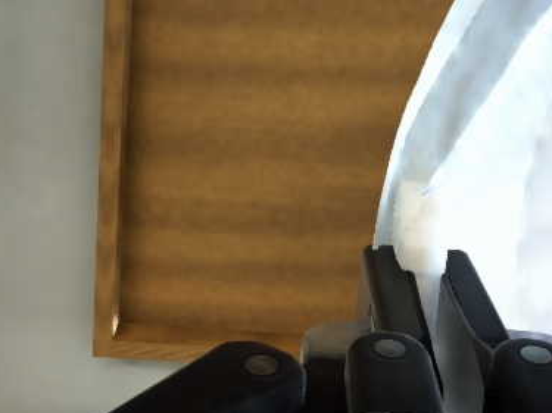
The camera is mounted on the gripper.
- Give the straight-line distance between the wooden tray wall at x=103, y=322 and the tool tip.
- It measures 9.1 in.
